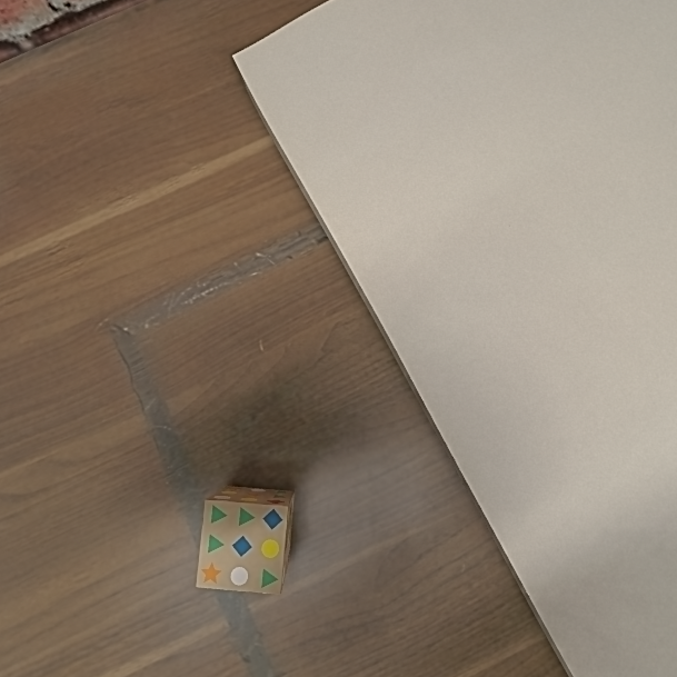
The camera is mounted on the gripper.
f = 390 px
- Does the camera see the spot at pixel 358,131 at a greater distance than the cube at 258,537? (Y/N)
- Y
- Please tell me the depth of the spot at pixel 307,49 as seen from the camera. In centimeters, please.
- 36.0cm
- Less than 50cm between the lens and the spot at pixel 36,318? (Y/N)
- Y
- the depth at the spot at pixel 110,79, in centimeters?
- 36.4cm
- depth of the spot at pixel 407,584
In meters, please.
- 0.278m
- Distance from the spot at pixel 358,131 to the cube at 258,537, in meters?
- 0.325m
